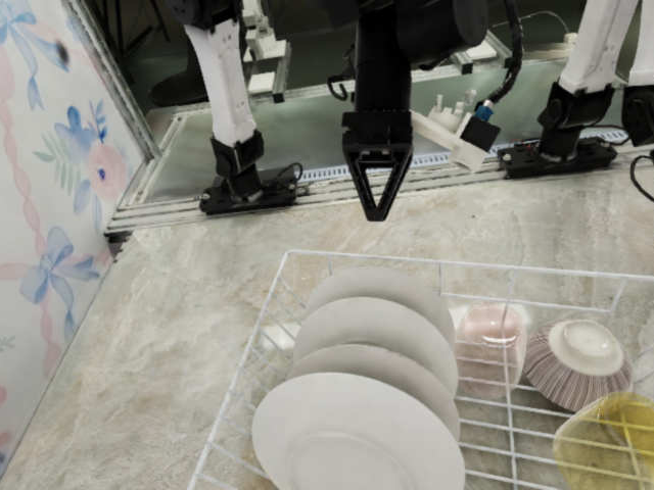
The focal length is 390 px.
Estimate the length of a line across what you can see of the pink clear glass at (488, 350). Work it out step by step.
Real span ≈ 11.3 cm
Edges: (484, 398), (494, 301)
Span in the image = √((494 − 484)² + (398 − 301)²) = 98 px
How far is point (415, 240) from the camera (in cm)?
66.9
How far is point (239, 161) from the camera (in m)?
0.687
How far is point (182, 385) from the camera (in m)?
0.536
